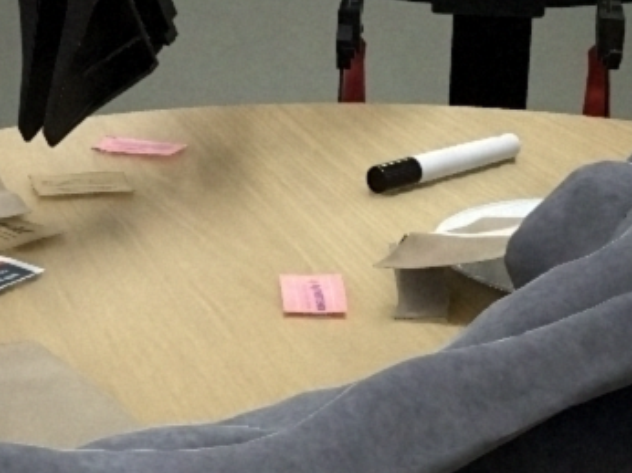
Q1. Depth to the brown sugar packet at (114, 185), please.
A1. Close to 1034 mm.

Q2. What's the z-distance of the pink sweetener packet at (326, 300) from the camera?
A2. Roughly 844 mm from the viewpoint.

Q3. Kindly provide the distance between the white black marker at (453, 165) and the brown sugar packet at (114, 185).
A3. I get 229 mm.

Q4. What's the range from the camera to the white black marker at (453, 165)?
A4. About 1076 mm from the camera.

